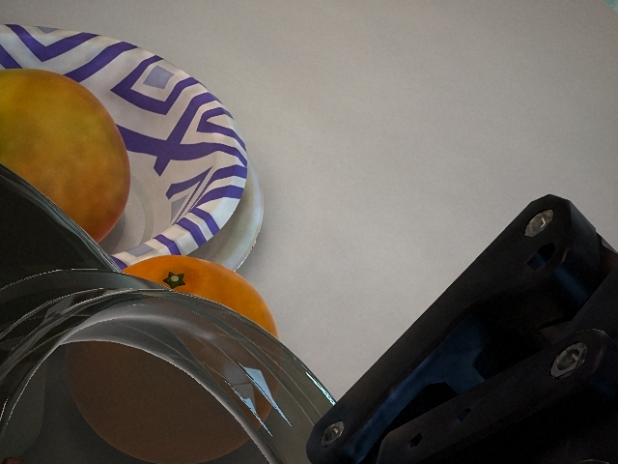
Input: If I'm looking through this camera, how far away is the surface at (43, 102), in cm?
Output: 46.5 cm
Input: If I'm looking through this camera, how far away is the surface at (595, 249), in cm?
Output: 22.6 cm
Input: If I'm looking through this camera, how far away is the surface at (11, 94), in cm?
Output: 46.9 cm
